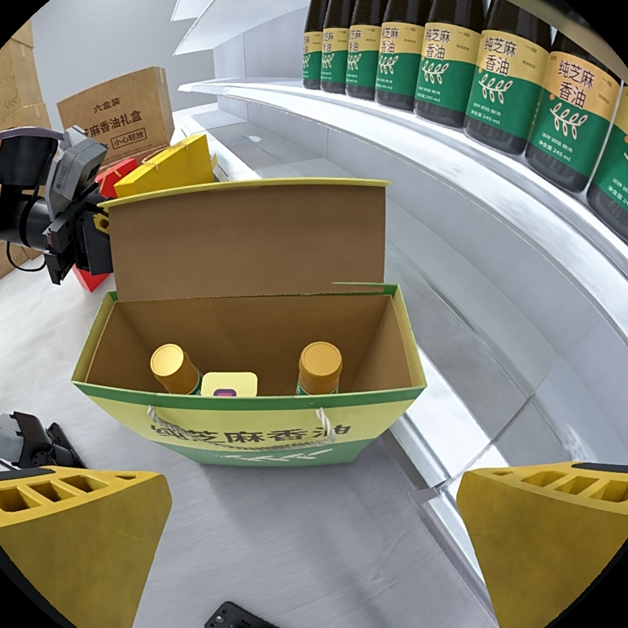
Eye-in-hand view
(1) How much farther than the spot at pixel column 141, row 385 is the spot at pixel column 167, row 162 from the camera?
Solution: It's 322 mm deeper.
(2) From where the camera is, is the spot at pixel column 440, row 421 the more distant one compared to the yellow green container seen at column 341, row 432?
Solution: Yes.
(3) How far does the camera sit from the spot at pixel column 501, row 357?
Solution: Roughly 379 mm.
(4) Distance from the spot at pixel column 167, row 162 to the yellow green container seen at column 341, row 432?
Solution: It's about 719 mm.
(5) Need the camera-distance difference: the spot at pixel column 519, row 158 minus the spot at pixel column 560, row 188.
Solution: Estimated 36 mm.
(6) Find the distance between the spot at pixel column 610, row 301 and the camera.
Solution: Around 99 mm.
